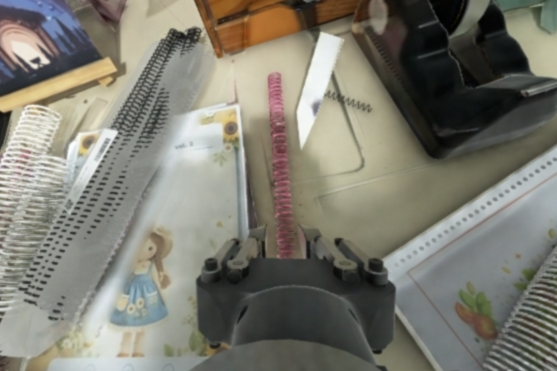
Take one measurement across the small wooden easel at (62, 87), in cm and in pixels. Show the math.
True span ≈ 17.2 cm
Opposite edges: (0, 110), (116, 68)
Apparent span = √((116 - 0)² + (110 - 68)²) = 123 px
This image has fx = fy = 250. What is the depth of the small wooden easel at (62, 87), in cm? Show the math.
Depth = focal length · true span / apparent span = 250 · 17.2 / 123 = 35.0 cm
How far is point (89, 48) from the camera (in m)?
0.330
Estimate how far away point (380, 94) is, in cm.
28.1
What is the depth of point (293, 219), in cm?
24.8
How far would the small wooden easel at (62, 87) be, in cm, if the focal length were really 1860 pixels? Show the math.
Depth = focal length · true span / apparent span = 1860 · 17.2 / 123 = 260.1 cm
